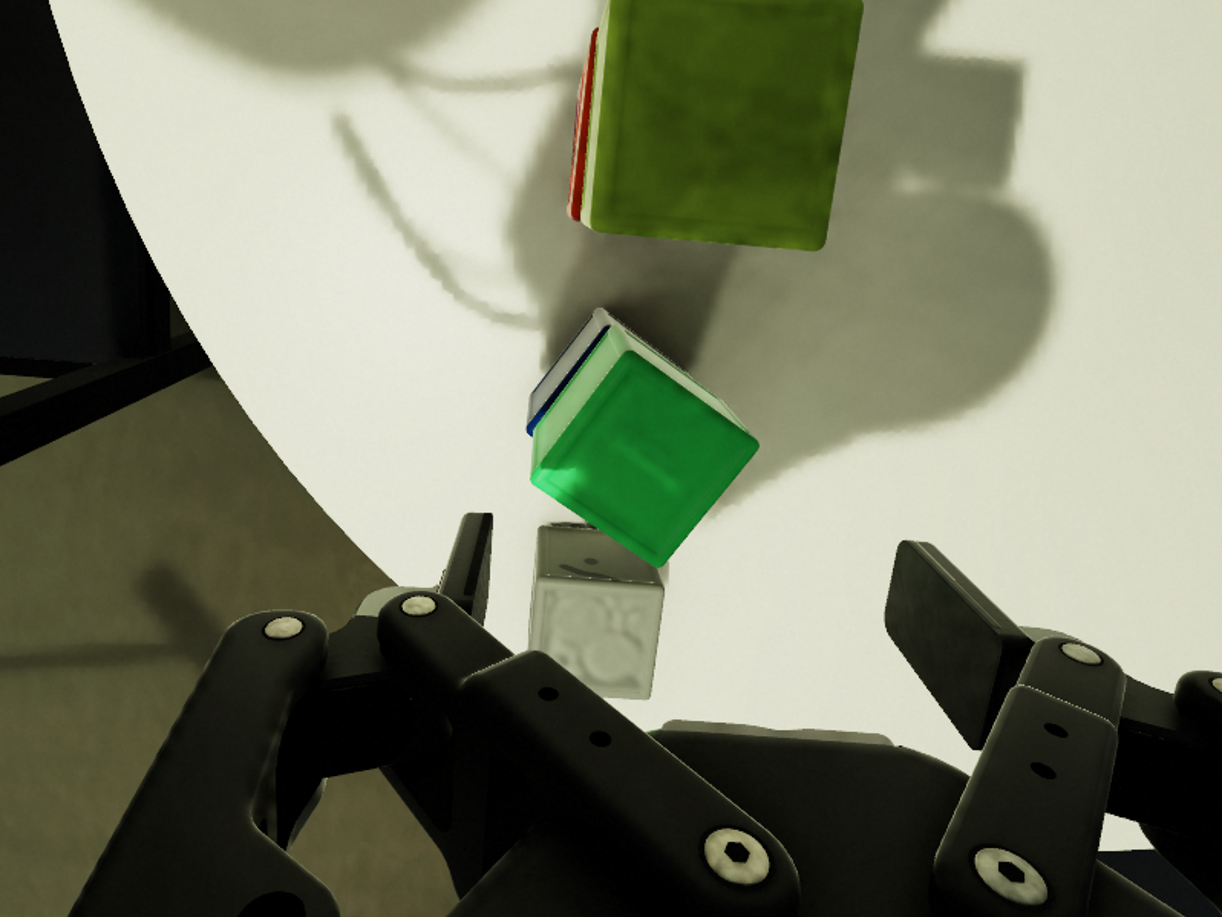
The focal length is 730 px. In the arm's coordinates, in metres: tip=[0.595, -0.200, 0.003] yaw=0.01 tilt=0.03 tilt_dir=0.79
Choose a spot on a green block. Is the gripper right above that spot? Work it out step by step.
Green block: pixel (663, 475)
Going straight down, the gripper lands at: (648, 453)
Gap right in the picture ≈ 0.005 m
Gap up in the picture ≈ -0.007 m
Picture right, in the arm's axes = (cos(yaw), sin(yaw)) = (cos(0.01), sin(0.01)) = (1.000, 0.010)
Picture up, in the arm's axes = (-sin(yaw), cos(yaw)) = (-0.010, 1.000)
Move = gap right * picture right + gap up * picture up = 0.005 * (1.000, 0.010) + (-0.007) * (-0.010, 1.000) = (0.005, -0.007) m
New position = tip + move = (0.595, -0.200) + (0.005, -0.007) = (0.600, -0.207) m
Distance to move = sqrt(0.005^2 + (-0.007)^2) = 0.009 m
Lined up (within 0.02 m)? 0.009 < 0.02, so yes
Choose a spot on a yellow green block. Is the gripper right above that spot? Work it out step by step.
Yellow green block: pixel (769, 69)
Going straight down, the gripper lands at: (648, 453)
Gap right in the picture ≈ 0.008 m
Gap up in the picture ≈ 0.104 m
Picture right, in the arm's axes = (cos(yaw), sin(yaw)) = (cos(0.01), sin(0.01)) = (1.000, 0.010)
Picture up, in the arm's axes = (-sin(yaw), cos(yaw)) = (-0.010, 1.000)
Move = gap right * picture right + gap up * picture up = 0.008 * (1.000, 0.010) + 0.104 * (-0.010, 1.000) = (0.007, 0.104) m
New position = tip + move = (0.595, -0.200) + (0.007, 0.104) = (0.602, -0.096) m
Distance to move = sqrt(0.007^2 + 0.104^2) = 0.104 m
Lined up (within 0.02 m)? 0.104 >= 0.02, so no
